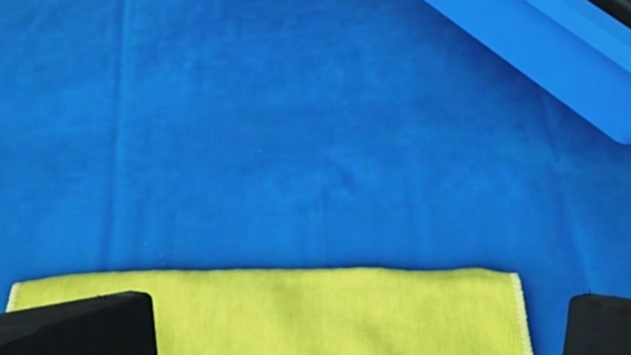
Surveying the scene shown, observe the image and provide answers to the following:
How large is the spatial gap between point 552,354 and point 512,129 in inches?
5.79

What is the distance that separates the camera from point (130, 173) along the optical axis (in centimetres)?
38.5

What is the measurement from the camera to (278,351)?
1.076 ft

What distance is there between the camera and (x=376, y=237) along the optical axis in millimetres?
366

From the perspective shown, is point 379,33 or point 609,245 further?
point 379,33

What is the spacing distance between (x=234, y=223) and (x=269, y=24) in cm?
15.6

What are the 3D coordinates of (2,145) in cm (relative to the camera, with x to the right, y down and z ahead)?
(-20.5, -2.1, 39.3)

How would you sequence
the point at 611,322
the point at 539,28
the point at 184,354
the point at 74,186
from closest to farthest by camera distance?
the point at 611,322 < the point at 539,28 < the point at 184,354 < the point at 74,186

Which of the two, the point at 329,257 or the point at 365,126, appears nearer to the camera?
the point at 329,257

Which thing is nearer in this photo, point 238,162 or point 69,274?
point 69,274

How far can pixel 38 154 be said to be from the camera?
15.38 inches

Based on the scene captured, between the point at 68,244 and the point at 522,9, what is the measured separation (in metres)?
0.293

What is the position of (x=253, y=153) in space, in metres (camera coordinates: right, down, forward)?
(-0.041, -0.016, 0.391)

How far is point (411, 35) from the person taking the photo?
43.1 cm

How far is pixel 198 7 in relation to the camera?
44.2 centimetres

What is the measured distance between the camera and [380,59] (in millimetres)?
422

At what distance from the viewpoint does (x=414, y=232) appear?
36.7cm

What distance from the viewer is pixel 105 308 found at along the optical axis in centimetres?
6.8

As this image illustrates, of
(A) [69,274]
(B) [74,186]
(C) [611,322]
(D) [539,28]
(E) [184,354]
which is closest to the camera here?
(C) [611,322]

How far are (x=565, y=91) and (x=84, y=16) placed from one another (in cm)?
33.7

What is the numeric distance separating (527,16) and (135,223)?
0.842 feet

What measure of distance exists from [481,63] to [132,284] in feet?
0.907

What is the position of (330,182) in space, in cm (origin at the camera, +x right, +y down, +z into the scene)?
(1.0, 0.3, 38.2)
